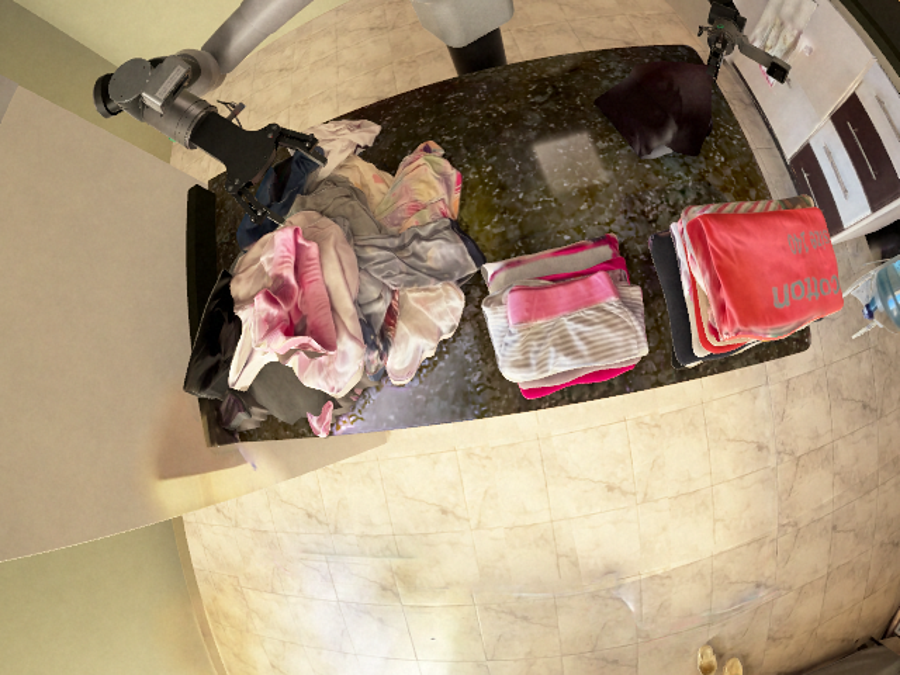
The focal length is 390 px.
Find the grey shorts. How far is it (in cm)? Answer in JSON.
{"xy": [449, 262], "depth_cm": 64.6}
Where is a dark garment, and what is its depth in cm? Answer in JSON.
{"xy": [664, 100], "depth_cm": 55.4}
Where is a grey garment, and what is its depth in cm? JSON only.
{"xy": [373, 303], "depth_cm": 58.6}
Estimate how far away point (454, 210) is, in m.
0.67
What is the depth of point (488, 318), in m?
0.56
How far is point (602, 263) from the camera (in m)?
0.56
